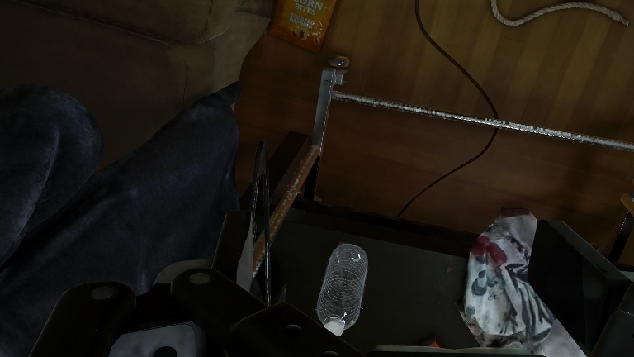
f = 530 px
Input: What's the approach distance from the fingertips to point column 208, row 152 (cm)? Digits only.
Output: 40.7
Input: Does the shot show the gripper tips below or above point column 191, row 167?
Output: below
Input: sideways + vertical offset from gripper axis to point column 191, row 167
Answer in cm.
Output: left 13.7, down 10.3
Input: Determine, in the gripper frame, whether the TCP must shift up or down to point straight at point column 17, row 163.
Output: down
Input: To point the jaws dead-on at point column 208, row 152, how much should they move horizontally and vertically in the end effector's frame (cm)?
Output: left 12.7, down 10.1
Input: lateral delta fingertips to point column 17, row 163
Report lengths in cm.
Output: left 20.7
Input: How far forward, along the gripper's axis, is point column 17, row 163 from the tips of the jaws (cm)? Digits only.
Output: 17.2
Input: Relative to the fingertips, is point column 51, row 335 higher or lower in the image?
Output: lower
